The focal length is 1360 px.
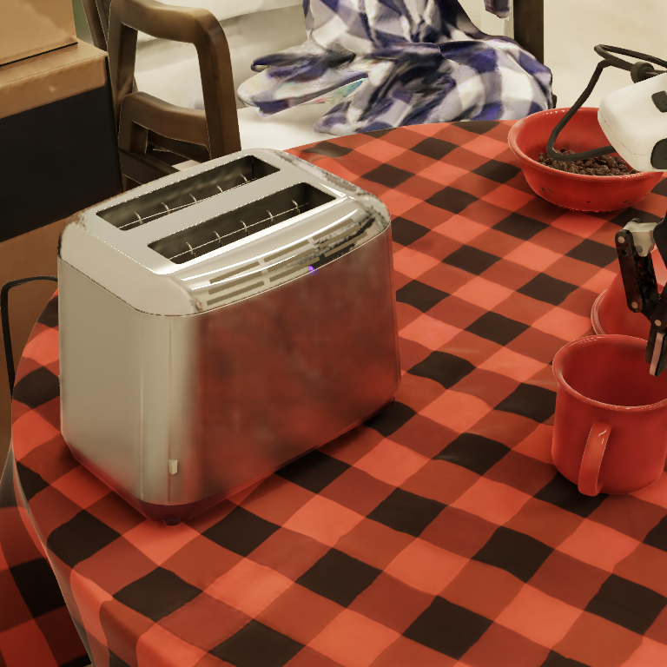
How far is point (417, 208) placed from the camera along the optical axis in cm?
131.4

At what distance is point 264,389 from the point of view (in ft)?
2.958

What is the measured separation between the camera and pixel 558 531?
3.013ft

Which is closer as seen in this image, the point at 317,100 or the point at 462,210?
the point at 462,210

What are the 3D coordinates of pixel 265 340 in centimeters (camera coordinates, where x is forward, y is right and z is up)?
(88.3, -4.4, -0.5)

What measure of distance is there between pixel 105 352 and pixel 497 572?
29.3 cm

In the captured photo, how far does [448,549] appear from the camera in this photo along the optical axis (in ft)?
2.967

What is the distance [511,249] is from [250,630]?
525mm

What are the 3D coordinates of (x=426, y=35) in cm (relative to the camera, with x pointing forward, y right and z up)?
(196.5, 13.5, 43.1)

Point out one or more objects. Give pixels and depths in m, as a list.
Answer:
- silver toaster (171, 354): 0.852 m
- red bowl (532, 137): 1.364 m

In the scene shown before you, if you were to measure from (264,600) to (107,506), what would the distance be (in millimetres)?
146

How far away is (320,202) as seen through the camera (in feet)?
3.103

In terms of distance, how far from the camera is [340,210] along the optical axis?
35.92 inches

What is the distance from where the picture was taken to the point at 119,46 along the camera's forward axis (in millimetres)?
1835

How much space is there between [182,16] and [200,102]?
1.468 ft

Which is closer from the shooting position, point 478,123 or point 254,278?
point 254,278

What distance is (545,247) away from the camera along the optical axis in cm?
124.9
